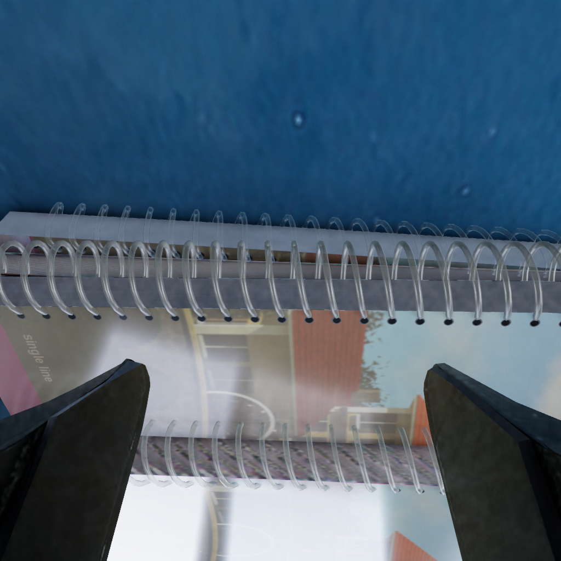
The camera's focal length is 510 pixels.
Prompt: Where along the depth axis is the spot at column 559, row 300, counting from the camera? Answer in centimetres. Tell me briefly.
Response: The spot at column 559, row 300 has a depth from the camera of 18.9 centimetres.

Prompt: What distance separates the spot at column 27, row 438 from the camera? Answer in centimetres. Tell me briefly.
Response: In this image, the depth of the spot at column 27, row 438 is roughly 9.0 centimetres.

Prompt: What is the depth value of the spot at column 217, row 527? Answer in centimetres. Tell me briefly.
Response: From the lens, the spot at column 217, row 527 is about 26.5 centimetres away.

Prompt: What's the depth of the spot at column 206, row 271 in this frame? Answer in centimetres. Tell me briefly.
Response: The estimated depth of the spot at column 206, row 271 from the camera is 21.7 centimetres.

